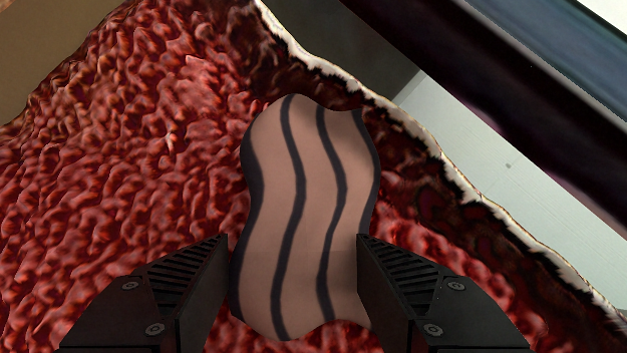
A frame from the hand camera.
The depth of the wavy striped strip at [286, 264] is 5.4 inches.
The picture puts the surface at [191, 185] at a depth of 7.0 inches.
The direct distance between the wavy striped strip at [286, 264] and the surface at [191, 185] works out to 3.2 inches.
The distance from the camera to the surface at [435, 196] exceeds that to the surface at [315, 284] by 1.8 inches.
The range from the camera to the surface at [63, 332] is 5.6 inches.
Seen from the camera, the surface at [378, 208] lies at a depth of 6.8 inches.
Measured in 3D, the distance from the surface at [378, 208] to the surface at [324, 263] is 2.0 inches.
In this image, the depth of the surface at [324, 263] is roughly 5.4 inches.
